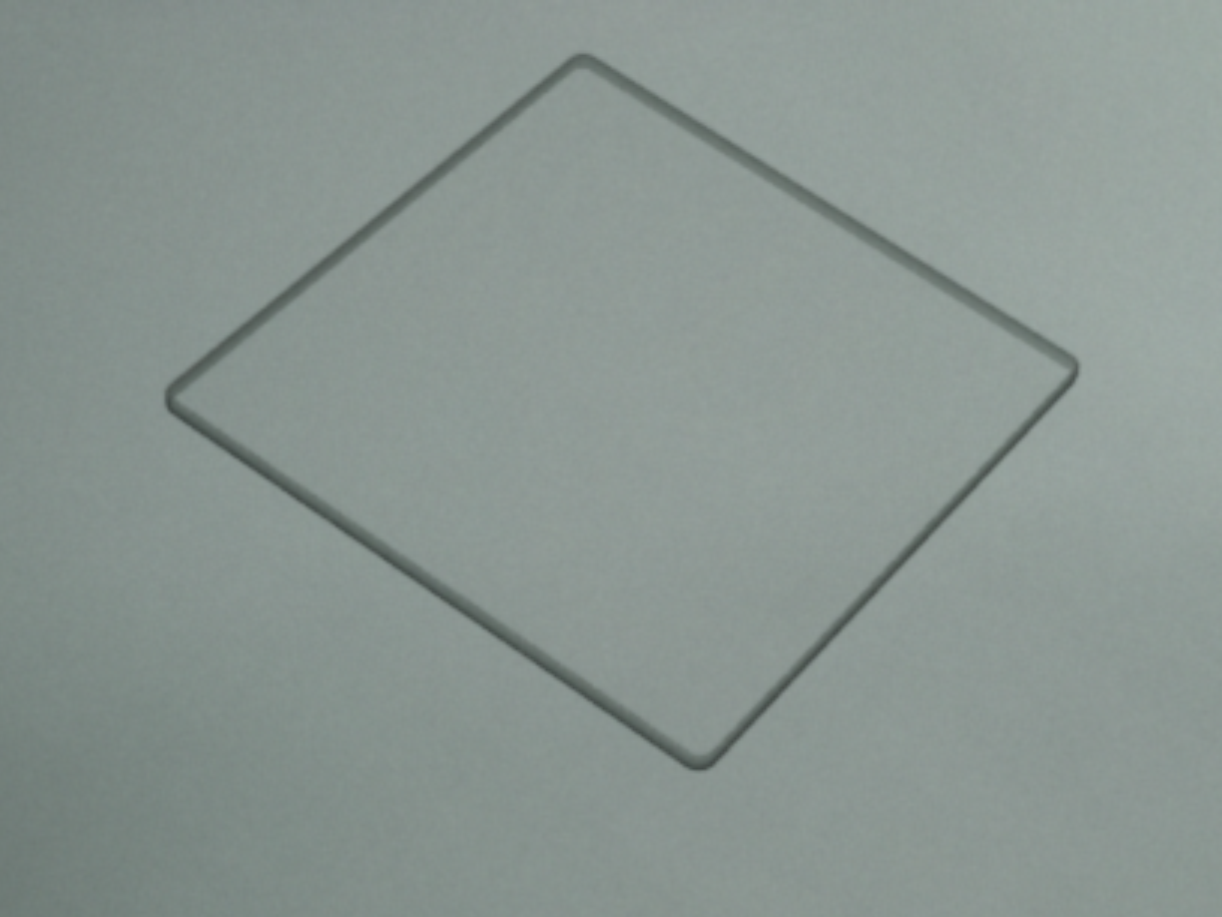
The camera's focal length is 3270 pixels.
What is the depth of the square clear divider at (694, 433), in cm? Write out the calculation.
Physical span ≈ 5.1 cm
Endpoints: (374, 213), (896, 572)
Span in pixels = √((896 - 374)² + (572 - 213)²) = 634 px
Distance from the camera = focal length × physical span / span in pixels = 3270 × 5.1 / 634 = 26.3 cm
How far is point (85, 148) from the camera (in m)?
0.26
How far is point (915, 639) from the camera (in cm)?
24.1
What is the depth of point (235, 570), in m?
0.23
